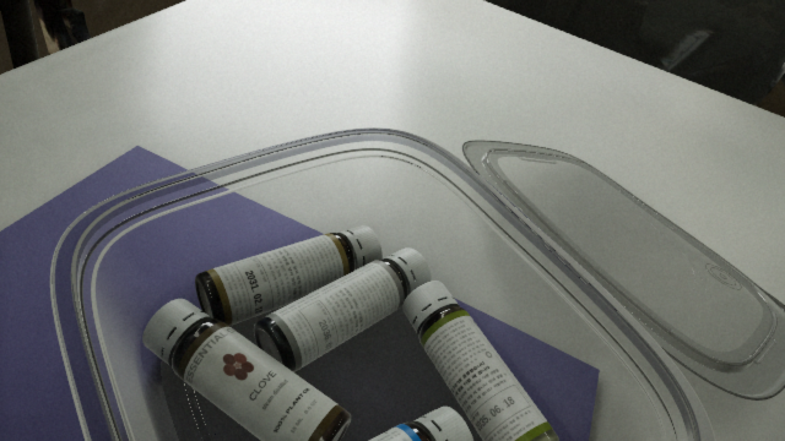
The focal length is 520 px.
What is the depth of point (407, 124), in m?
0.353
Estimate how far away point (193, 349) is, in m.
0.179
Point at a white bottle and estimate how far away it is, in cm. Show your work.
Pixel: (334, 322)
Endpoints: (317, 289), (348, 340)
Span in the image = sqrt((348 - 317)^2 + (340 - 289)^2) = 60 px
Physical span ≈ 2.4 cm
Distance = focal length * physical span / span in the image = 520 * 2.4 / 60 = 20.8 cm
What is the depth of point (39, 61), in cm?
31.5
